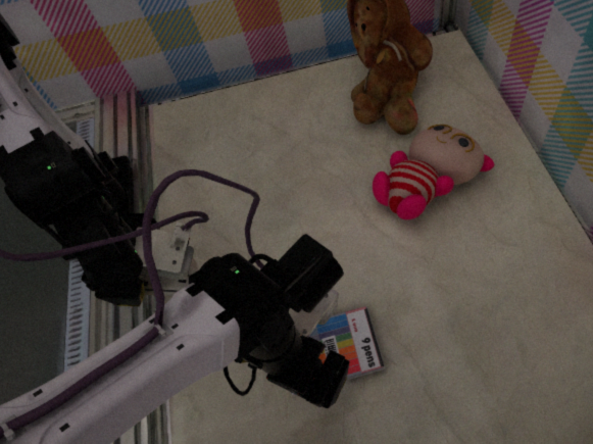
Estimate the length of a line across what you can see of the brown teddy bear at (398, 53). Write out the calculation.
True span: about 14.4 cm
Edges: (358, 56), (432, 52)
Span in the image = sqrt((432 - 358)^2 + (56 - 52)^2) = 74 px
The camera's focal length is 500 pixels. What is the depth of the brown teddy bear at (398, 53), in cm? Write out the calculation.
Distance = focal length * true span / span in the image = 500 * 14.4 / 74 = 97.3 cm
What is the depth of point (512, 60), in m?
0.939
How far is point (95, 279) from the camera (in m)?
0.536
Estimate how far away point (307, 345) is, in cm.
58.5
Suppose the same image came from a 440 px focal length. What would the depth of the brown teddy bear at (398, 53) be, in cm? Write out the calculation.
Distance = focal length * true span / span in the image = 440 * 14.4 / 74 = 85.6 cm
